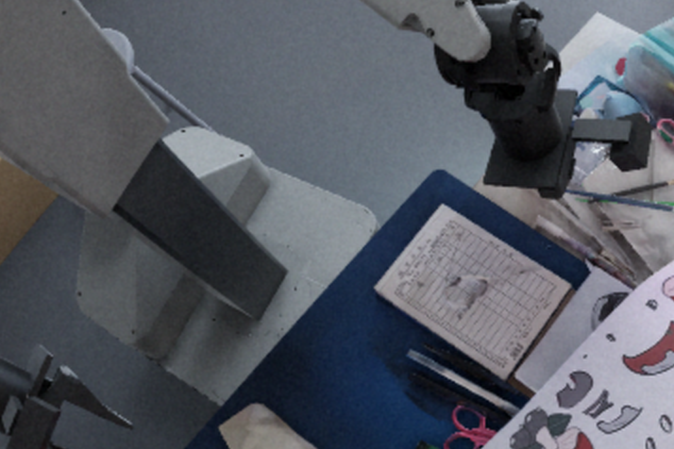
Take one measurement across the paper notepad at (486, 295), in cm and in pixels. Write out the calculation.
Real size ≈ 12.4 cm
Endpoints: (452, 344), (518, 251)
Apparent size = sqrt((518 - 452)^2 + (344 - 251)^2) = 114 px
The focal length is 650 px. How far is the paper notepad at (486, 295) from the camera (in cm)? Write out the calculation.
Distance = focal length * real size / apparent size = 650 * 12.4 / 114 = 70.7 cm
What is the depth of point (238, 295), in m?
1.184
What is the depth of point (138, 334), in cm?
119.0
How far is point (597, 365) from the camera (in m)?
0.584
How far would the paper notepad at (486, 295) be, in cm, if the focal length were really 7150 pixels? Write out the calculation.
Distance = focal length * real size / apparent size = 7150 * 12.4 / 114 = 777.7 cm
